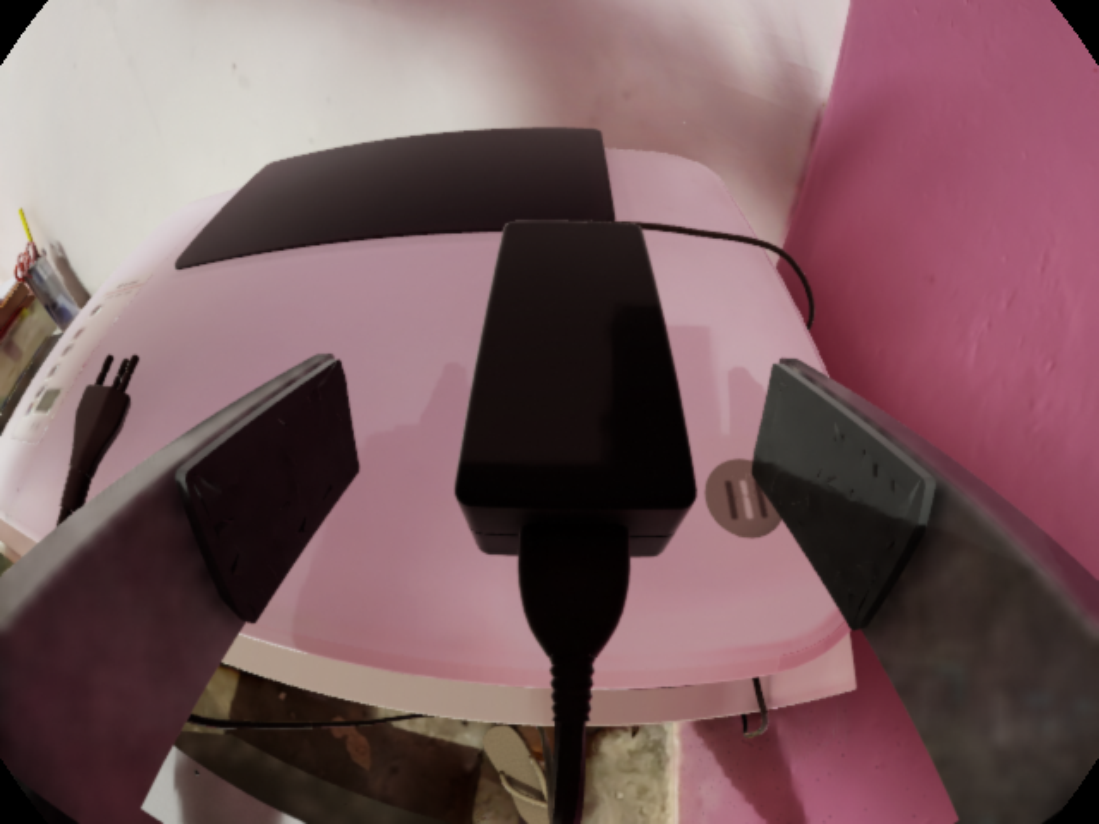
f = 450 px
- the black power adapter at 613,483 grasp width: 43 millimetres
